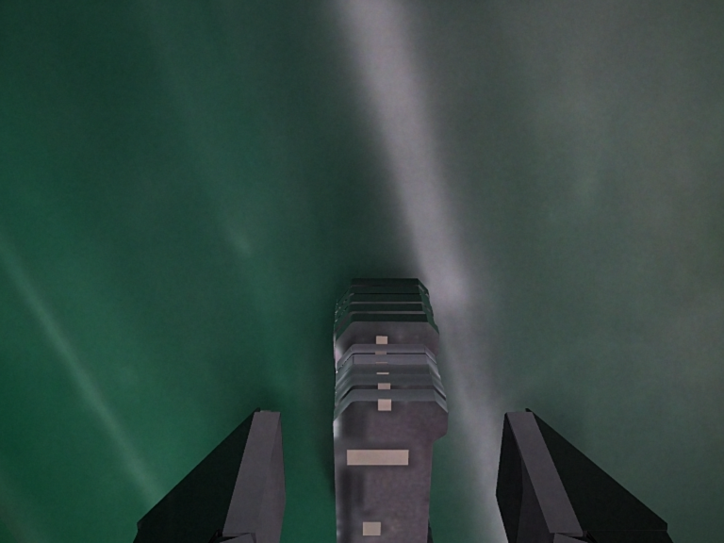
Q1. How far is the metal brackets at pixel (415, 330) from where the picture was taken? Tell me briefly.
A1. In this image, the depth of the metal brackets at pixel (415, 330) is roughly 129 mm.

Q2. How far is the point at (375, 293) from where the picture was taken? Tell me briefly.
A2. In this image, the depth of the point at (375, 293) is roughly 140 mm.

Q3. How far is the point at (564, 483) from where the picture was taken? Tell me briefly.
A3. In this image, the depth of the point at (564, 483) is roughly 123 mm.

